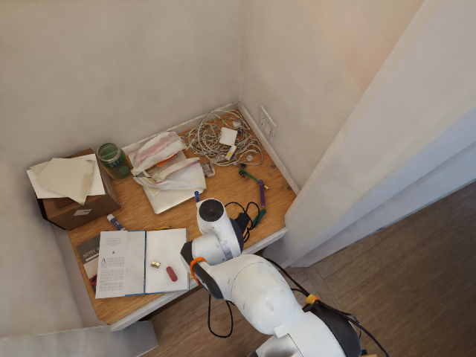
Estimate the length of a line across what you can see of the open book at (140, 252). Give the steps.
Real size ≈ 23.2 cm
Edge pixels: (140, 230), (142, 294)
Size in pixels = sqrt((142 - 140)^2 + (294 - 230)^2) = 64 px
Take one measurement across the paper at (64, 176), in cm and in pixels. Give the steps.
Real size ≈ 13.8 cm
Edge pixels: (59, 193), (71, 158)
Size in pixels = sqrt((71 - 59)^2 + (193 - 158)^2) = 37 px
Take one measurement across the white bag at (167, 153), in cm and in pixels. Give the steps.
Real size ≈ 25.1 cm
Edge pixels: (167, 131), (169, 190)
Size in pixels = sqrt((169 - 167)^2 + (190 - 131)^2) = 59 px
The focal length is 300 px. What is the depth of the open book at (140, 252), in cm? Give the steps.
Depth = focal length * real size / size in pixels = 300 * 23.2 / 64 = 108.8 cm
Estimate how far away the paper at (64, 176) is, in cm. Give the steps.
Depth = focal length * real size / size in pixels = 300 * 13.8 / 37 = 111.9 cm
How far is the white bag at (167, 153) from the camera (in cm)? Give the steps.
Depth = focal length * real size / size in pixels = 300 * 25.1 / 59 = 127.6 cm
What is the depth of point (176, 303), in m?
1.78
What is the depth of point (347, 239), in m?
1.19
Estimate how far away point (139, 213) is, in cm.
123.3
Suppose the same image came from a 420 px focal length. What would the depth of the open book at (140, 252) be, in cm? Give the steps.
Depth = focal length * real size / size in pixels = 420 * 23.2 / 64 = 152.2 cm
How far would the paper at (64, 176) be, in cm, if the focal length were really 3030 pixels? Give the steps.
Depth = focal length * real size / size in pixels = 3030 * 13.8 / 37 = 1130.1 cm
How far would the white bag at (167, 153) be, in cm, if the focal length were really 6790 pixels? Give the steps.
Depth = focal length * real size / size in pixels = 6790 * 25.1 / 59 = 2888.6 cm
